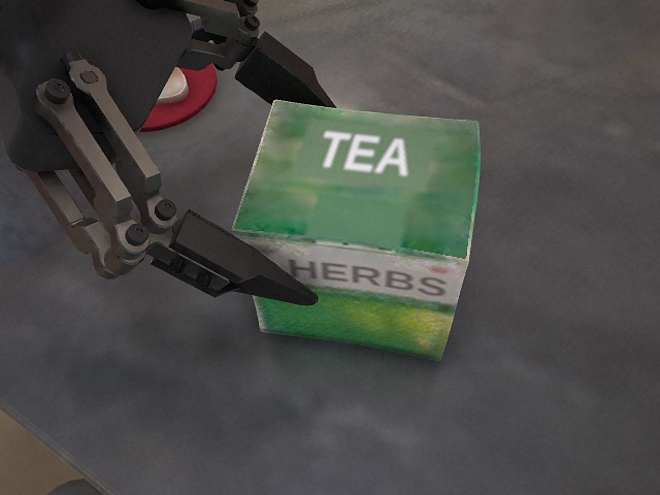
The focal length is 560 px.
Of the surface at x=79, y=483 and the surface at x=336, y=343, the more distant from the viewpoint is the surface at x=79, y=483.
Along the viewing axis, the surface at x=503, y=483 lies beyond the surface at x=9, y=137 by 0.047 meters.
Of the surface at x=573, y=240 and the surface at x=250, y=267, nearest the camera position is the surface at x=250, y=267.
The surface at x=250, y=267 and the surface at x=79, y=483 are 0.648 meters apart.
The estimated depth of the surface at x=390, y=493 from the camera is 0.214 meters.
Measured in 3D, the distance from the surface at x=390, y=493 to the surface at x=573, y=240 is 0.151 meters.
